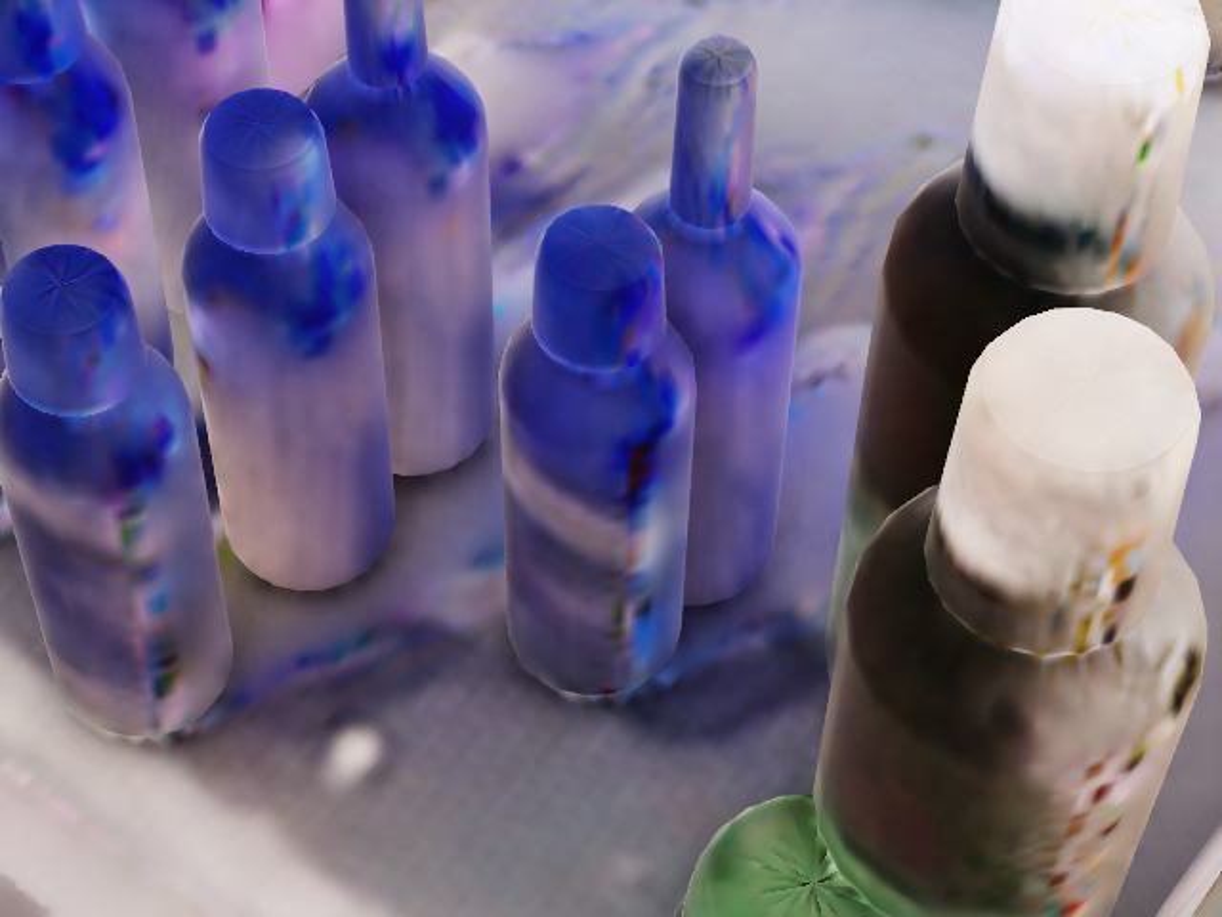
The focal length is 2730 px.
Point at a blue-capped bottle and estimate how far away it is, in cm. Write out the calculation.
Location: (256, 295)
Opposite edges: (193, 347), (379, 331)
Size in pixels = √((379 - 193)² + (347 - 331)²) = 187 px
True size ≈ 2.4 cm
Distance from the camera = focal length · true size / size in pixels = 2730 · 2.4 / 187 = 35.0 cm
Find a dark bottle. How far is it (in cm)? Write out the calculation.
Location: (1045, 755)
Opposite edges: (849, 588), (1206, 649)
Size in pixels = √((1206 - 849)² + (649 - 588)²) = 362 px
True size ≈ 3.8 cm
Distance from the camera = focal length · true size / size in pixels = 2730 · 3.8 / 362 = 28.7 cm
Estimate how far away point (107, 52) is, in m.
0.35
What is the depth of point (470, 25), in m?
0.45
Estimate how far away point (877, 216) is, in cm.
42.4
